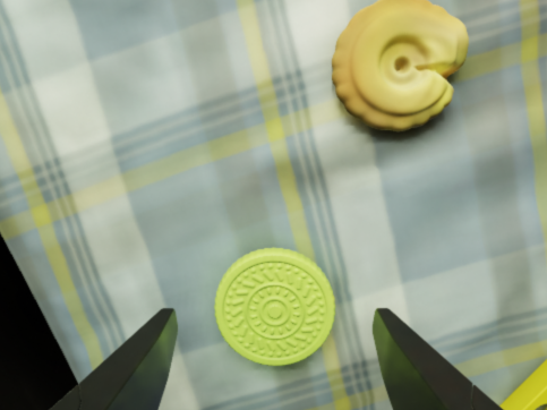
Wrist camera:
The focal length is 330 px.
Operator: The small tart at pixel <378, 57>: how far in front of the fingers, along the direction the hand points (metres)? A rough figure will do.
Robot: 0.03
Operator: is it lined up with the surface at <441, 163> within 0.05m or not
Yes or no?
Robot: no
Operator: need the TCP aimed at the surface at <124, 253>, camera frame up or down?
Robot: up
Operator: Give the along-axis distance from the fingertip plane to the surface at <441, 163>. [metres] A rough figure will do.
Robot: 0.03
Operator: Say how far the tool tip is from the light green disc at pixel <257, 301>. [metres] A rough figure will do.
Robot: 0.01
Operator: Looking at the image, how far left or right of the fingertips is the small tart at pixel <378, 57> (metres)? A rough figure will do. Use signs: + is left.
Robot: -0.03
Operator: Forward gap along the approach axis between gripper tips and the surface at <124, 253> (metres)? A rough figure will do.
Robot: 0.02
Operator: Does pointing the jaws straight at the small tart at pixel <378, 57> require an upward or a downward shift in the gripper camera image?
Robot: up
